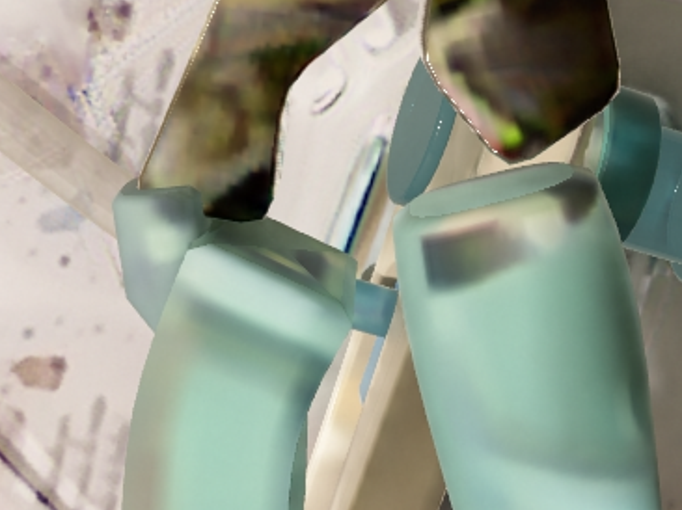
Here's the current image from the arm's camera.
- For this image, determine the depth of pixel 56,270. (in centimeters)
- 18.9 centimeters.
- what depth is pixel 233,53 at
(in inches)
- 3.8 inches.
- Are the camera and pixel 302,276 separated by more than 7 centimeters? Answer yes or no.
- Yes.
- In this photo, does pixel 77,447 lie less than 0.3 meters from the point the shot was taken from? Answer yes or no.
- Yes.
